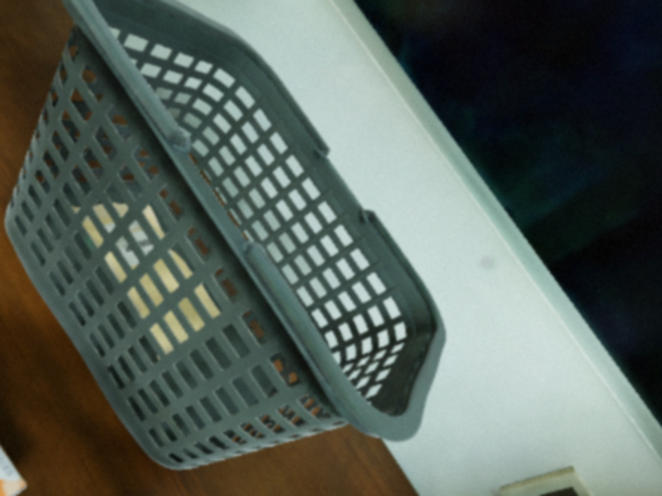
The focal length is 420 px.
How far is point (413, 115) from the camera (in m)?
0.66
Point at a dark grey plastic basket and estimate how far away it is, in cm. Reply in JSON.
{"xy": [41, 218], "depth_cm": 39.5}
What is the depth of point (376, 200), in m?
0.71
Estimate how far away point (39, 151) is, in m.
0.37
